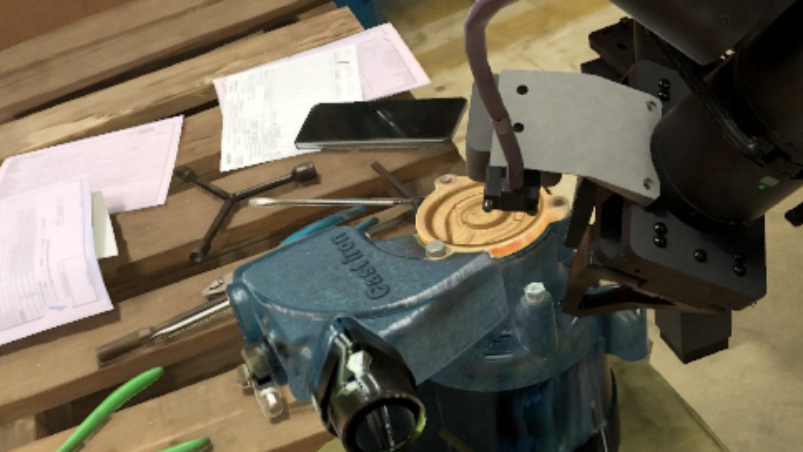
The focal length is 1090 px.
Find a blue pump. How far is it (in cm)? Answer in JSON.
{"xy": [339, 334], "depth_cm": 52.4}
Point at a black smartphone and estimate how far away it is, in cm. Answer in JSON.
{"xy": [414, 123], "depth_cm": 105.2}
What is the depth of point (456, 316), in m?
0.566
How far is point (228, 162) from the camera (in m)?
1.101
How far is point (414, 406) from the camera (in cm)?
52.1
